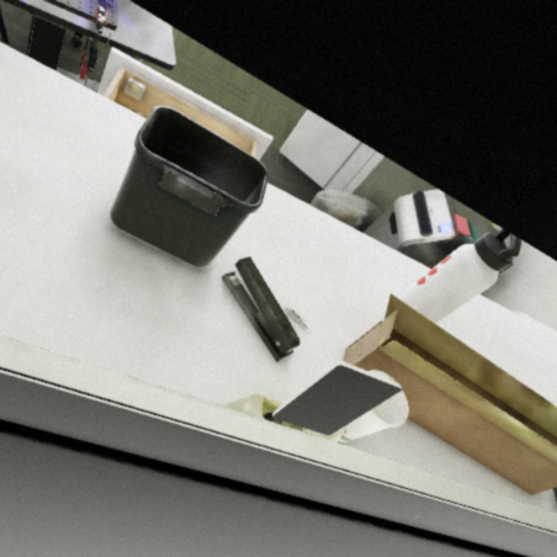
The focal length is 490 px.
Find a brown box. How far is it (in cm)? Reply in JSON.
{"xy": [466, 420], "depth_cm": 81.4}
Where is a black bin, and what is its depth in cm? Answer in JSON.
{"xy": [173, 194], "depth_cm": 66.9}
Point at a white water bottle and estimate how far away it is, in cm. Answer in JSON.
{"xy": [431, 291], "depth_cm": 92.0}
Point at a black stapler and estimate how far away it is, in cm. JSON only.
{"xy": [281, 339], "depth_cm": 75.0}
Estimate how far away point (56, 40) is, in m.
1.221
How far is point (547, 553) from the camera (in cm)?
80.2
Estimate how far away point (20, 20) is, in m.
2.295
